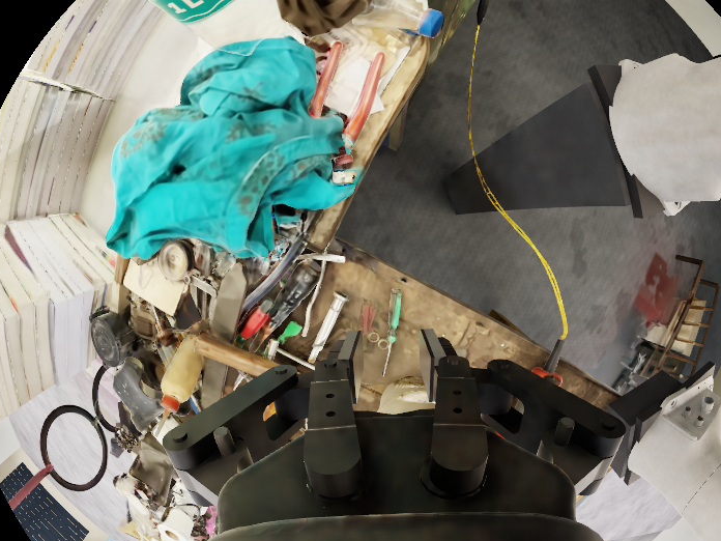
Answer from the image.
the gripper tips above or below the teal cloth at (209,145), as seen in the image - Below
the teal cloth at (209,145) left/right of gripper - Left
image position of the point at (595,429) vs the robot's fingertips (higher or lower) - Lower
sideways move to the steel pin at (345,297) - 5 cm to the left
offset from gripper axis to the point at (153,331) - 33 cm to the left / 6 cm down
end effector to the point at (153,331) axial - 17 cm
